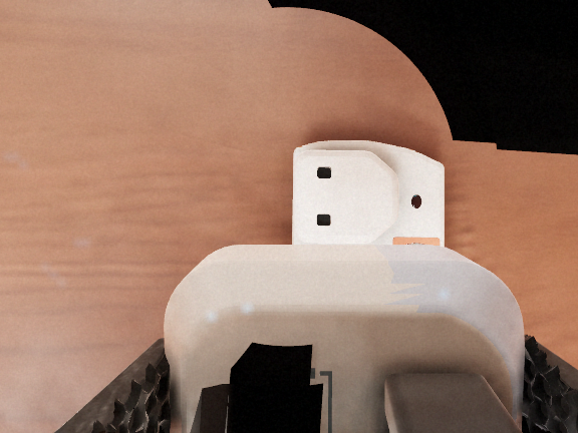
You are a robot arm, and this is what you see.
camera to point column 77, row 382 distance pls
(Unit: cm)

Close to 25.5 centimetres.

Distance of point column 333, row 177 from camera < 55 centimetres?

Yes.

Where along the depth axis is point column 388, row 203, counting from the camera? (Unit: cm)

Roughly 21.9 centimetres.

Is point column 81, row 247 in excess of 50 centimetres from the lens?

No.

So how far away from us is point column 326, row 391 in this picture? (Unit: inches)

Maybe 3.5 inches.

